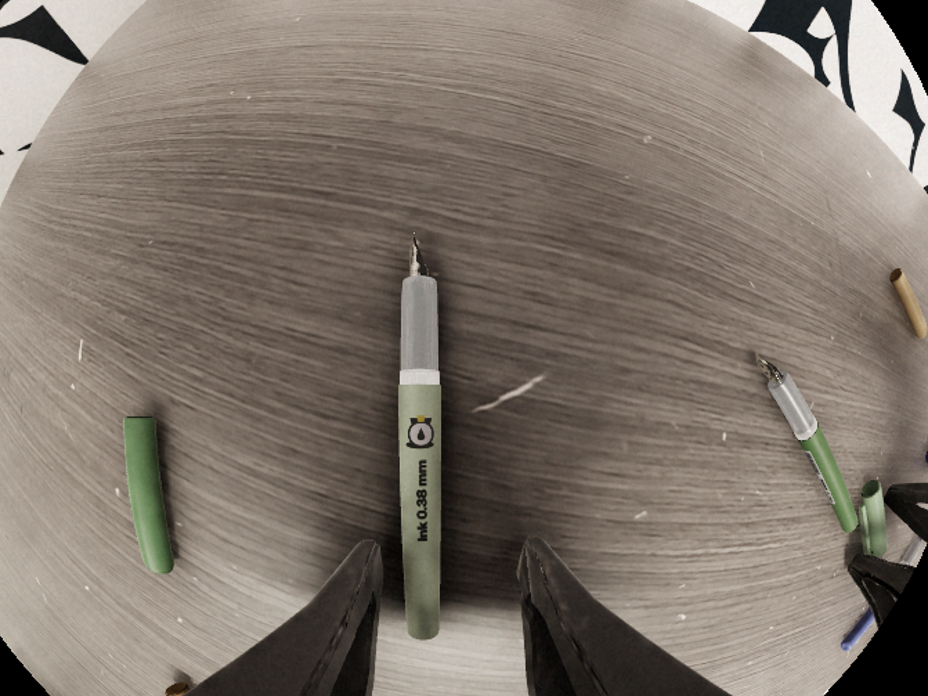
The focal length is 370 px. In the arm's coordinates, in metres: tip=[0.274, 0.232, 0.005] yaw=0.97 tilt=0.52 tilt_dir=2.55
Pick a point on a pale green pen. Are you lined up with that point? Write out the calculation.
Pale green pen: at (426, 401)
Going straight down, the gripper lands at: (449, 547)
Gap right in the image ≈ -0.007 m
Gap up in the image ≈ 0.045 m
Image right, in the arm's axes = (cos(yaw), sin(yaw)) = (cos(0.97), sin(0.97)) = (0.565, 0.825)
Image up, in the arm's axes = (-sin(yaw), cos(yaw)) = (-0.825, 0.565)
Move = gap right × image right + gap up × image up = -0.007 × (0.565, 0.825) + 0.045 × (-0.825, 0.565) = (-0.041, 0.020) m
New position = tip + move = (0.274, 0.232) + (-0.041, 0.020) = (0.233, 0.252) m
Length of the move = √((-0.041)² + 0.020²) = 0.046 m
Lined up (within 0.02 m)? 0.046 ≥ 0.02, so no
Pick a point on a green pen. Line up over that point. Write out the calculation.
Green pen: at (811, 436)
Going straight down, the gripper lands at: (449, 547)
Gap right in the image ≈ 0.144 m
Gap up in the image ≈ 0.018 m
Image right, in the arm's axes = (cos(yaw), sin(yaw)) = (cos(0.97), sin(0.97)) = (0.565, 0.825)
Image up, in the arm's axes = (-sin(yaw), cos(yaw)) = (-0.825, 0.565)
Move = gap right × image right + gap up × image up = 0.144 × (0.565, 0.825) + 0.018 × (-0.825, 0.565) = (0.067, 0.129) m
New position = tip + move = (0.274, 0.232) + (0.067, 0.129) = (0.341, 0.361) m
Length of the move = √(0.067² + 0.129²) = 0.145 m
Lined up to begin with (within 0.02 m)? 0.145 ≥ 0.02, so no
